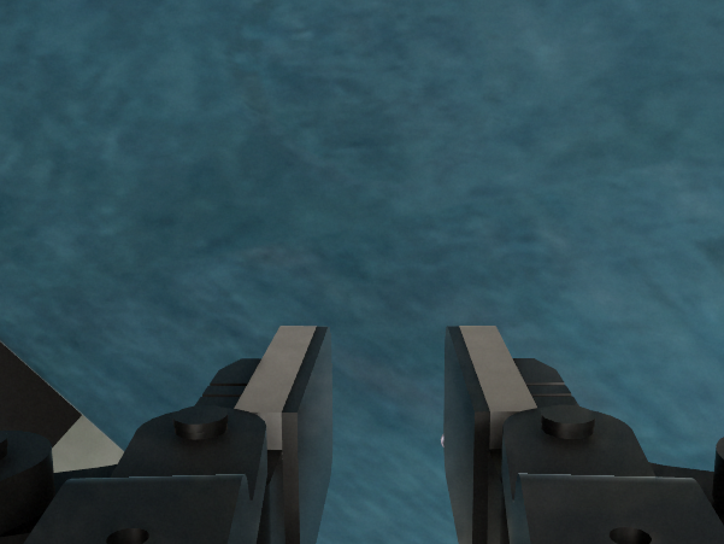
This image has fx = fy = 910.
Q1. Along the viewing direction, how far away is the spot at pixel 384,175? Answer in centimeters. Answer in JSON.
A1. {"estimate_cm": 27.7}

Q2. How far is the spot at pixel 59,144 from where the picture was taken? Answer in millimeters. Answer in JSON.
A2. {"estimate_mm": 278}

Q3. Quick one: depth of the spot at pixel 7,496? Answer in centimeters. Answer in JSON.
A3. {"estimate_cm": 7.6}

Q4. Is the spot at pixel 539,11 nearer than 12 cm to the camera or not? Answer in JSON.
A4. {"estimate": false}

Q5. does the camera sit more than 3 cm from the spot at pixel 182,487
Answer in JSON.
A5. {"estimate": true}

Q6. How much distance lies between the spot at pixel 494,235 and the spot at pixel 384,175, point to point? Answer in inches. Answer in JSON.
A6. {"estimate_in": 1.5}

